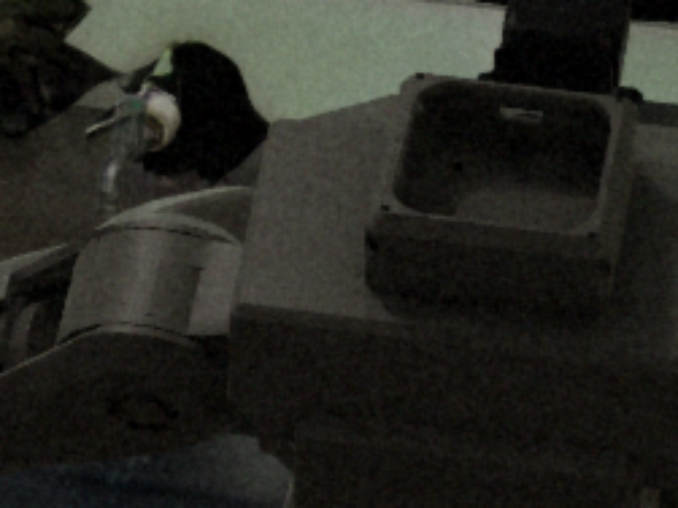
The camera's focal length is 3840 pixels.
Give me the direct distance from the black cloth at <36, 63> to pixel <555, 49>. Answer in m.
0.93
Tell me how far into the scene the black cloth at <36, 63> sits, measured from the camera. Answer in m.
3.08
Camera distance of pixel <363, 204> (m)?
2.06
